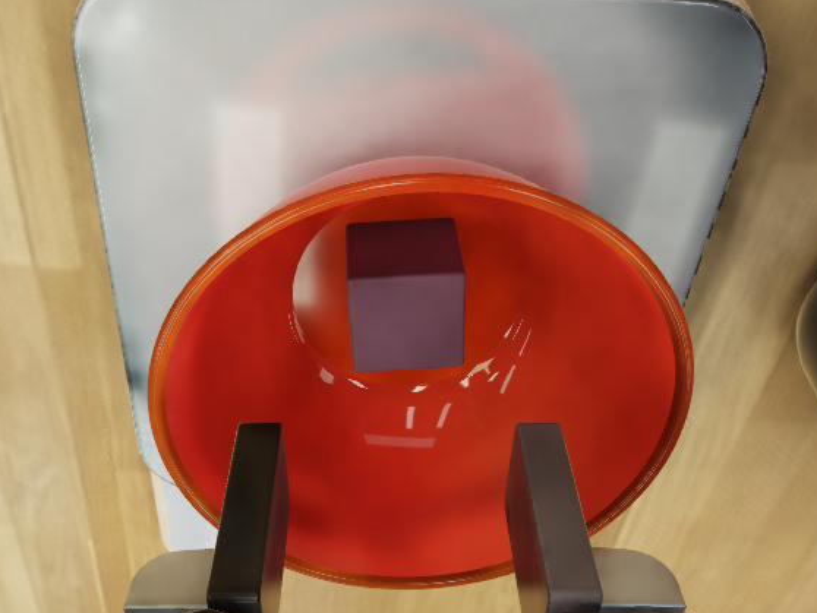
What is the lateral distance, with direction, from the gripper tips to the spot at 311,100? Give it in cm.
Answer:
left: 1.8
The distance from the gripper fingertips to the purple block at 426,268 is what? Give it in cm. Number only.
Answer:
4.9
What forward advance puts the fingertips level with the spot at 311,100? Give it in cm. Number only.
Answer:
7.3
